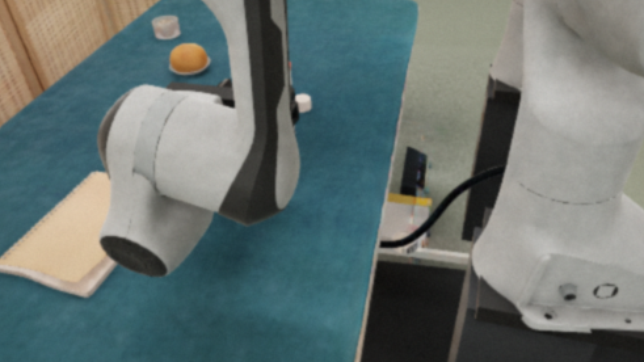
<question>The brown bread bun at (186, 53) is how far from the camera?</question>
<answer>42.1 in</answer>
<question>The point at (472, 273) is how far from the camera?</question>
<answer>25.1 in</answer>
<question>The point at (110, 100) is how far from the camera?</question>
<answer>40.1 in</answer>
<question>The point at (214, 298) is how far from the camera?</question>
<answer>24.3 in</answer>
<question>The point at (554, 34) is how far from the camera?</question>
<answer>18.2 in</answer>
<question>The point at (588, 285) is how far from the camera?</question>
<answer>21.2 in</answer>
<question>Depth-wise, which is further back, the point at (172, 126) or the point at (501, 280)?</question>
<answer>The point at (501, 280)</answer>
<question>Next, the distance between the point at (214, 298) and the brown bread bun at (186, 53).</question>
<answer>24.4 in</answer>
